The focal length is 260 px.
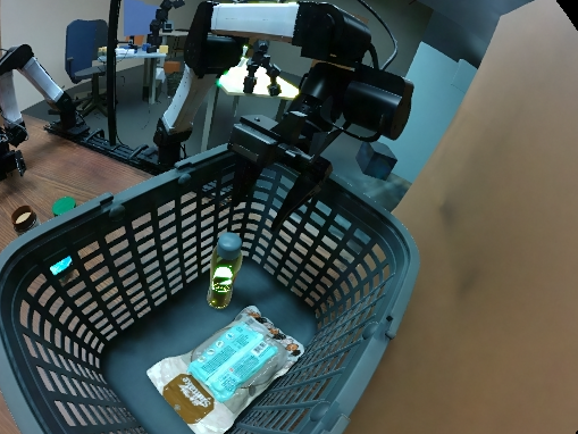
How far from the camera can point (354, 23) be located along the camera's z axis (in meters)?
0.219

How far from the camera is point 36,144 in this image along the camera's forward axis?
60.1 cm

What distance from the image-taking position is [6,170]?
1.308ft

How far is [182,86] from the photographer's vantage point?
445 millimetres

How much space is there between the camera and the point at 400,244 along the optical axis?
12.40 inches

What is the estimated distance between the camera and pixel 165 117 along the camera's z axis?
521mm

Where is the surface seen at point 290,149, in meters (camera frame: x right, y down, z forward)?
(0.002, -0.057, 0.212)

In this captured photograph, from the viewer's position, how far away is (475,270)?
7.89 inches

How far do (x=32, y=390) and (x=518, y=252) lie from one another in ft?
1.258

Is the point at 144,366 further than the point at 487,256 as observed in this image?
Yes

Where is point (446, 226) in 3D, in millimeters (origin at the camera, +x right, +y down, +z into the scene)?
(207, 10, 294)

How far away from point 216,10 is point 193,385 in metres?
0.560

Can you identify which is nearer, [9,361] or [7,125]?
[9,361]

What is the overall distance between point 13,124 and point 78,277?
0.695 m

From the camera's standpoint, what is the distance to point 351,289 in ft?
1.258

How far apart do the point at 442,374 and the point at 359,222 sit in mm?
228

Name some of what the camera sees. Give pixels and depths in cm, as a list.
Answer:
- yellow oil bottle (220,295): 38.8 cm
- light teal packet (227,368): 30.4 cm
- grey plastic basket (27,391): 7.6 cm

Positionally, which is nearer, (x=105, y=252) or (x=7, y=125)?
(x=105, y=252)
